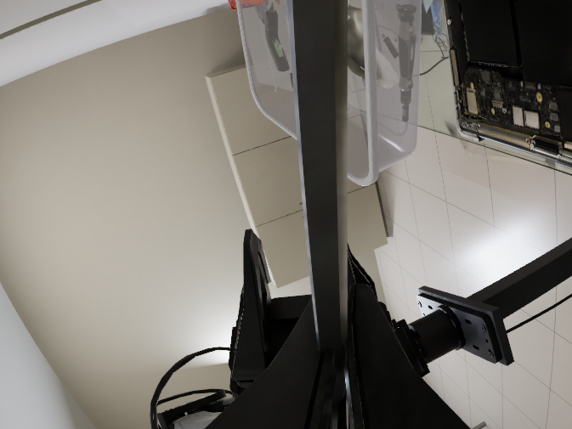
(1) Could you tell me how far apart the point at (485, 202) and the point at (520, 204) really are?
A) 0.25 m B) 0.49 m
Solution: A
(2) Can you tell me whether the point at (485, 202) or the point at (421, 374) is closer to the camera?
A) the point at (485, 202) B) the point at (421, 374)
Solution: B
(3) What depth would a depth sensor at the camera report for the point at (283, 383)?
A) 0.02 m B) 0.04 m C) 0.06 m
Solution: C
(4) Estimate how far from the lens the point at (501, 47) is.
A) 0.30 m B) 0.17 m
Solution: A
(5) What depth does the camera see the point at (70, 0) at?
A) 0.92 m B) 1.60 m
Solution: A
